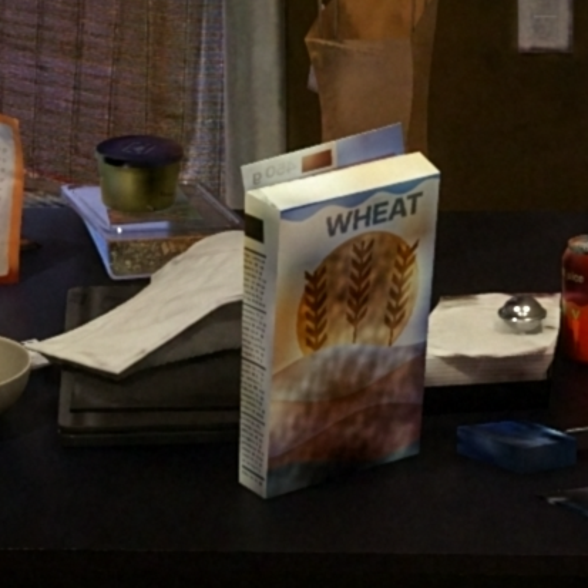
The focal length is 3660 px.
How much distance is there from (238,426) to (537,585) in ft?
1.132

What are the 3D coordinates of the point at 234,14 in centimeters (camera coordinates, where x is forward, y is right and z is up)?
(468.0, -7.6, 35.7)

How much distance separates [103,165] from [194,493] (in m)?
0.660

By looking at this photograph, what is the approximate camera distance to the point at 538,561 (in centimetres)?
328.1

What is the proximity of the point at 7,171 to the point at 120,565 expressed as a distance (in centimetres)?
73.4

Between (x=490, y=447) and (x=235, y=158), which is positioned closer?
(x=490, y=447)

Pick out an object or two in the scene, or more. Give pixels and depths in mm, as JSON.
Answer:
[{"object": "white cloth", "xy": [197, 289], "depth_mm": 3694}, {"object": "black flat case", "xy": [157, 434], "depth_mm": 3516}, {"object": "tall food box", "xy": [305, 306], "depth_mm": 3350}, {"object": "brown paper bag", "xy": [355, 49], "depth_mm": 3852}]

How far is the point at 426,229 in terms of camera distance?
341.3cm

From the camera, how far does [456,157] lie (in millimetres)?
4743

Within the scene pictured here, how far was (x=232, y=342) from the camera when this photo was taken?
12.068ft

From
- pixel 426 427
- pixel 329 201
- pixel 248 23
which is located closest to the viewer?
pixel 329 201

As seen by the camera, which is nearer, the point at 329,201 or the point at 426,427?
the point at 329,201

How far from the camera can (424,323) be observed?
3.449 metres

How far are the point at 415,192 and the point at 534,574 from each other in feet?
1.228

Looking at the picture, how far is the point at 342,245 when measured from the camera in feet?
11.001

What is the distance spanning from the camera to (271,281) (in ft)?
10.910

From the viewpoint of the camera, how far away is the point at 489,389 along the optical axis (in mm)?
3581

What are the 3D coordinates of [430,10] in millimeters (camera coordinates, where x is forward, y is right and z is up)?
(3988, 149, 308)
